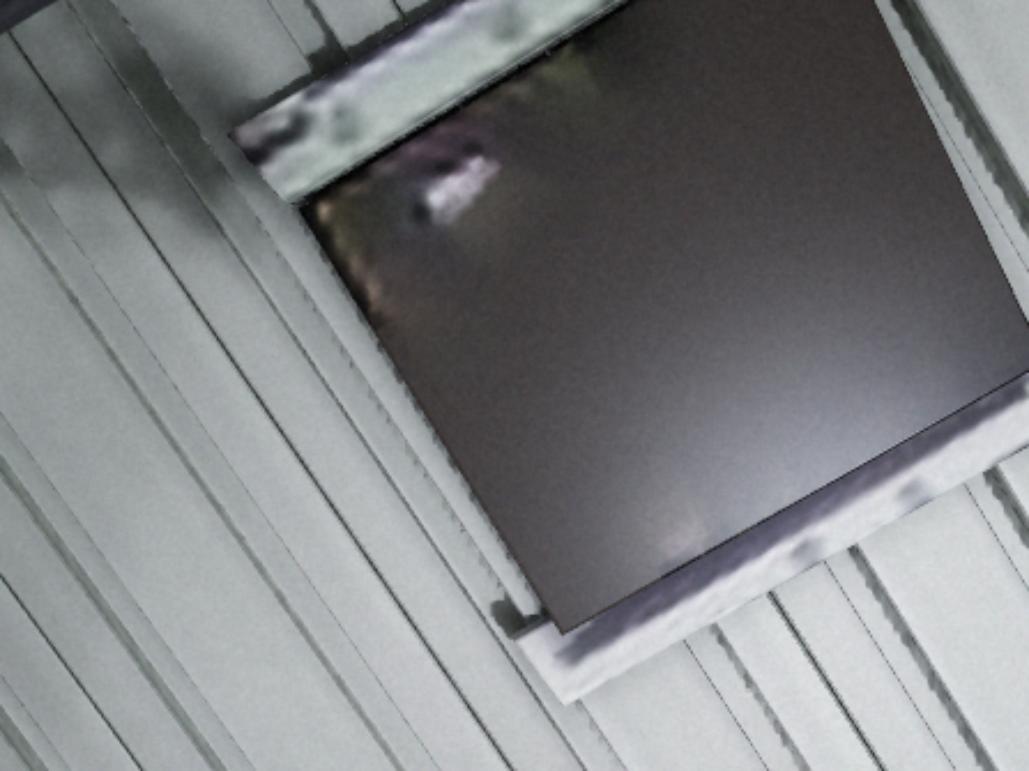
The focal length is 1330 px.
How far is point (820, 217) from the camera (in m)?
0.35
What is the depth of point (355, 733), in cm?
38.6
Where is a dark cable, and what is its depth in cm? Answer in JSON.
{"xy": [1, 17], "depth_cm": 25.9}
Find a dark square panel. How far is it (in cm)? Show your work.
Location: (717, 304)
Opposite edges: (439, 439), (948, 155)
Apparent span = √((948 − 439)² + (439 − 155)²) = 583 px
True span ≈ 15.3 cm
Depth = focal length × true span ÷ apparent span = 1330 × 15.3 ÷ 583 = 34.9 cm
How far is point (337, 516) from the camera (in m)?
0.38
